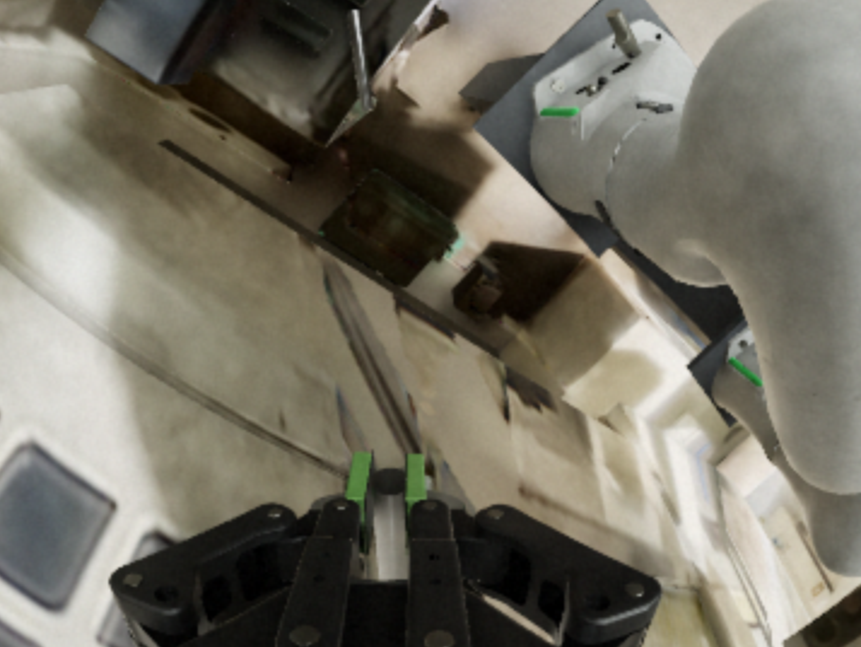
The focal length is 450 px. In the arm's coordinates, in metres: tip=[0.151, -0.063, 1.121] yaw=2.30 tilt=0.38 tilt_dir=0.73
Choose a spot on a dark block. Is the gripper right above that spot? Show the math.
Dark block: pixel (293, 27)
Spot straight below the gripper: (405, 132)
Offset right in the picture: about -0.111 m
Offset up in the picture: about 0.202 m
Picture right, in the arm's axes = (cos(yaw), sin(yaw)) = (cos(2.30), sin(2.30)) = (-0.666, 0.746)
Picture up, in the arm's axes = (-sin(yaw), cos(yaw)) = (-0.746, -0.666)
Move = offset right * picture right + offset up * picture up = -0.111 * (-0.666, 0.746) + 0.202 * (-0.746, -0.666) = (-0.077, -0.217) m
Goal = tip + move = (0.151, -0.063) + (-0.077, -0.217) = (0.074, -0.280) m
Distance to move = sqrt((-0.077)^2 + (-0.217)^2) = 0.230 m
Lined up (within 0.02 m)? 0.230 >= 0.02, so no
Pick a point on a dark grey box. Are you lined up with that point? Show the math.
Dark grey box: pixel (165, 22)
Spot straight below the gripper: (405, 132)
Offset right in the picture: about -0.234 m
Offset up in the picture: about 0.221 m
Picture right, in the arm's axes = (cos(yaw), sin(yaw)) = (cos(2.30), sin(2.30)) = (-0.666, 0.746)
Picture up, in the arm's axes = (-sin(yaw), cos(yaw)) = (-0.746, -0.666)
Move = offset right * picture right + offset up * picture up = -0.234 * (-0.666, 0.746) + 0.221 * (-0.746, -0.666) = (-0.009, -0.322) m
Goal = tip + move = (0.151, -0.063) + (-0.009, -0.322) = (0.142, -0.385) m
Distance to move = sqrt((-0.009)^2 + (-0.322)^2) = 0.322 m
Lined up (within 0.02 m)? 0.322 >= 0.02, so no
